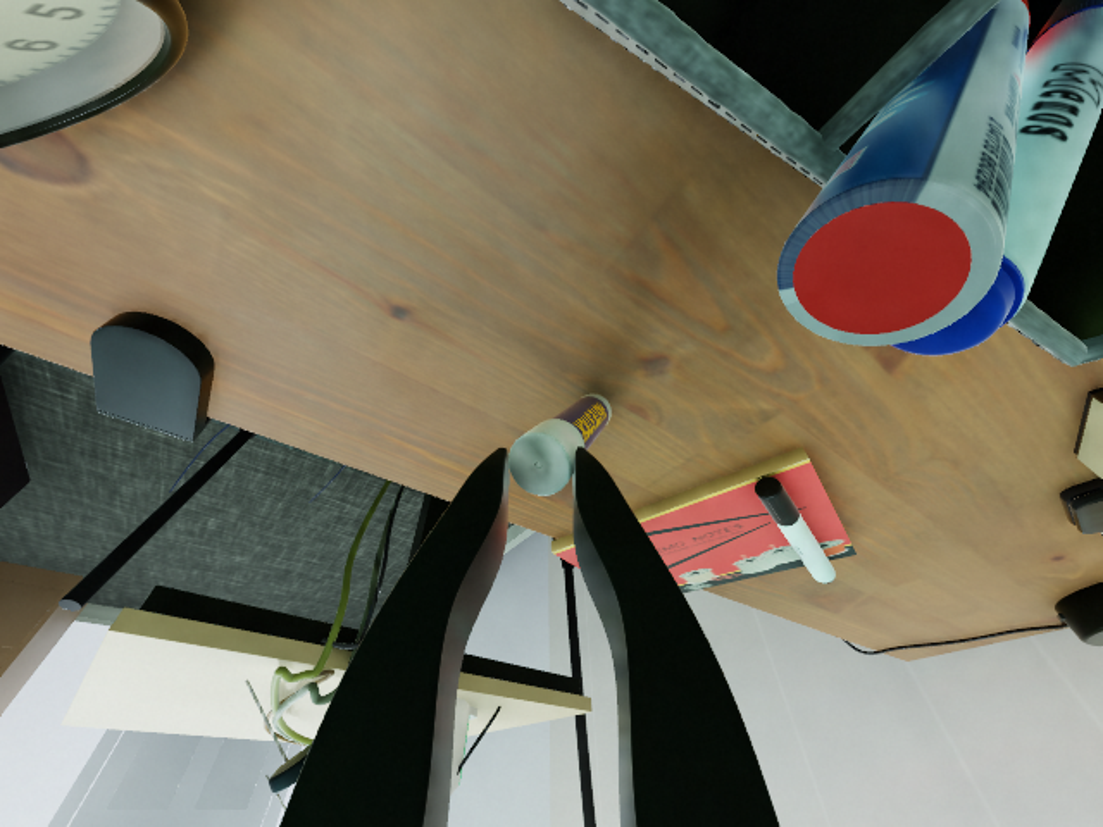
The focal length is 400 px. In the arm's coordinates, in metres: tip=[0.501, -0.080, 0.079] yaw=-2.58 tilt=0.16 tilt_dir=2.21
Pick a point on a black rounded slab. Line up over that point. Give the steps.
Black rounded slab: pixel (154, 350)
Going straight down, the gripper lands at: (544, 424)
Offset right in the image ≈ -0.158 m
Offset up in the image ≈ 0.007 m
Image right, in the arm's axes = (cos(yaw), sin(yaw)) = (cos(-2.58), sin(-2.58)) = (-0.846, -0.533)
Image up, in the arm's axes = (-sin(yaw), cos(yaw)) = (0.533, -0.846)
Move = offset right × image right + offset up × image up = -0.158 × (-0.846, -0.533) + 0.007 × (0.533, -0.846) = (0.137, 0.078) m
Goal = tip + move = (0.501, -0.080) + (0.137, 0.078) = (0.638, -0.002) m
Length of the move = √(0.137² + 0.078²) = 0.158 m
Lined up before moving (within 0.02 m)? 0.158 ≥ 0.02, so no
